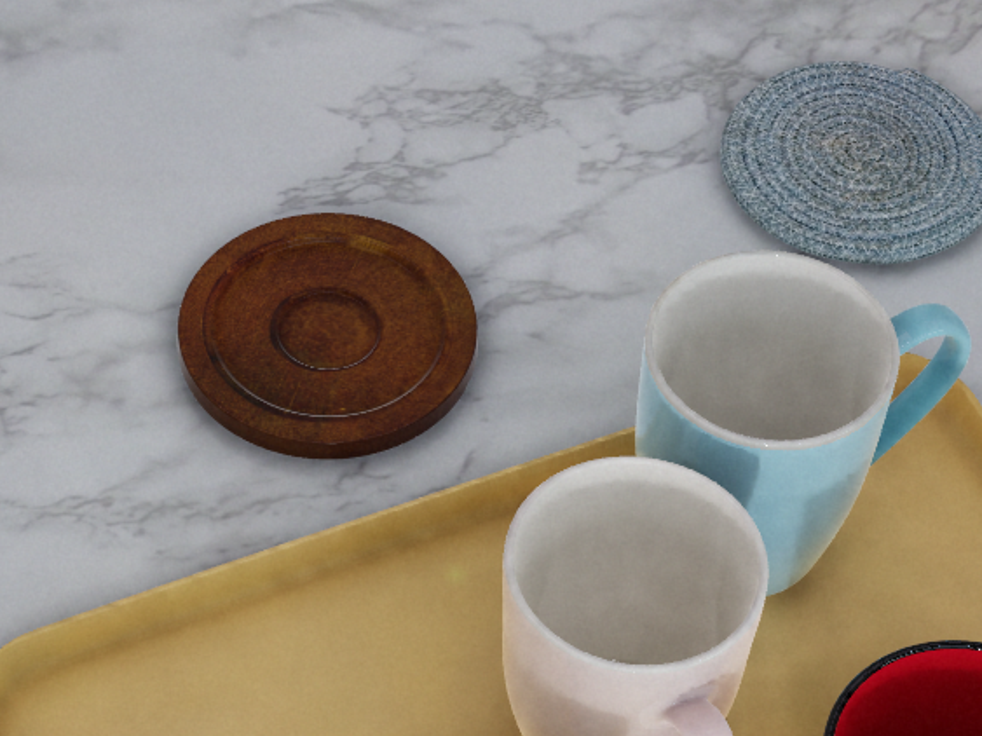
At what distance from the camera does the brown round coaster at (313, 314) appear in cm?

105.0cm

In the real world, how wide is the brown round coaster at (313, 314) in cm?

10.9cm

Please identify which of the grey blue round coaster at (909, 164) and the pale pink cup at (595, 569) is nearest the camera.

the pale pink cup

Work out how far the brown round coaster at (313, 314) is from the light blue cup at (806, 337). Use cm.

19.3cm

